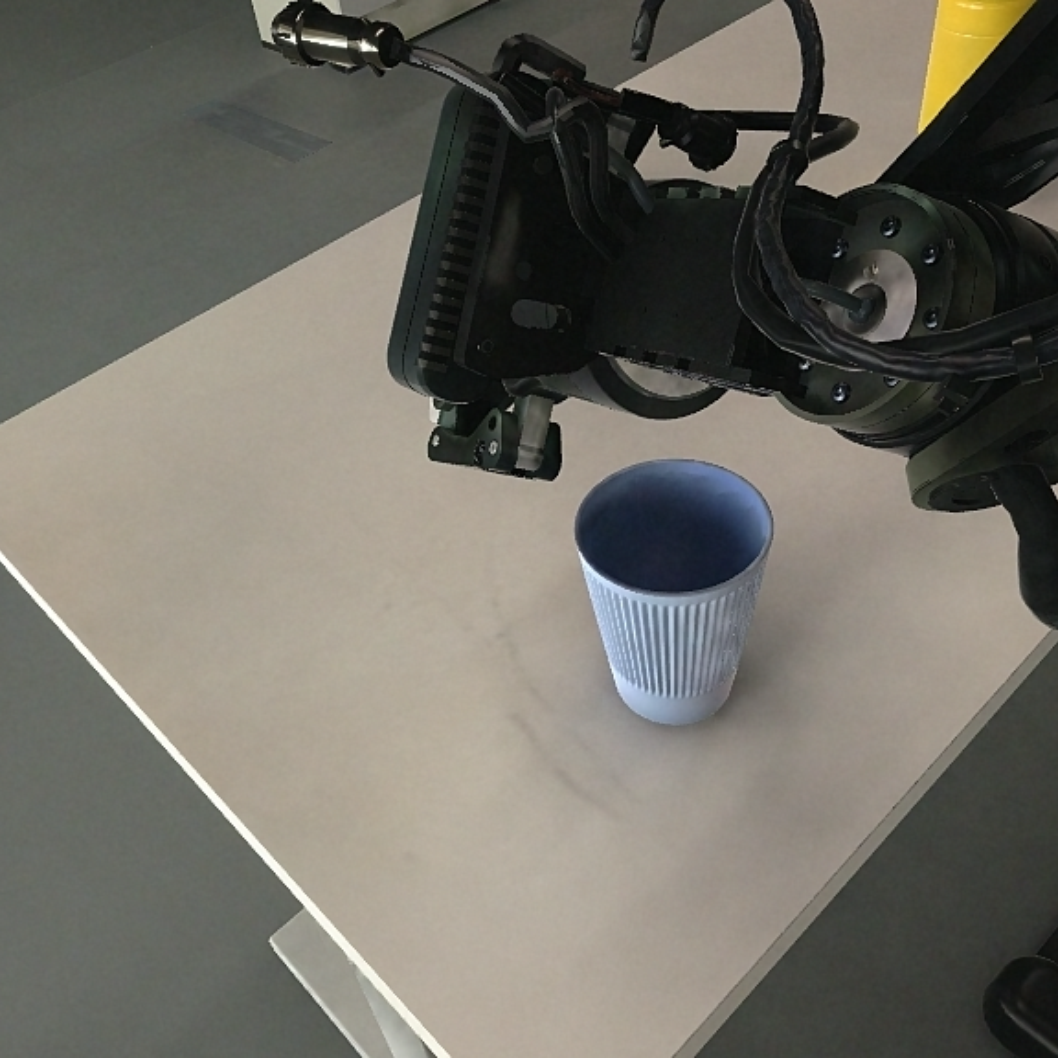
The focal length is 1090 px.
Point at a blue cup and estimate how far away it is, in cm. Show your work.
Pixel: (711, 553)
Edge pixels: (628, 705), (692, 459)
Apparent size = sqrt((692 - 628)^2 + (705 - 459)^2) = 254 px
Actual size ≈ 11.8 cm
Depth = focal length * actual size / apparent size = 1090 * 11.8 / 254 = 50.6 cm
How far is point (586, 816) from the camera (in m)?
0.480
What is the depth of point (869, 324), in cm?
23.9
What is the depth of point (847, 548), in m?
0.572
